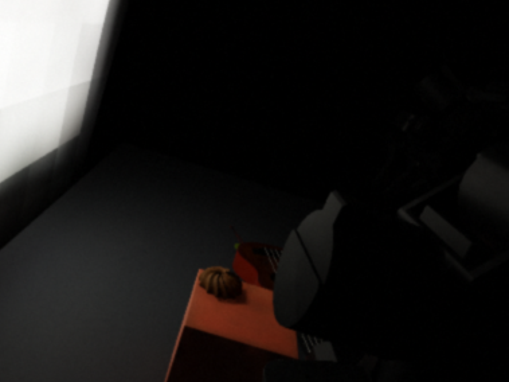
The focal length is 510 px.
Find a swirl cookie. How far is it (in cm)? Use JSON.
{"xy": [214, 283], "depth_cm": 48.0}
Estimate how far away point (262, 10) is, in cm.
131.3
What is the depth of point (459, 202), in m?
0.270
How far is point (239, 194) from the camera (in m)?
1.089
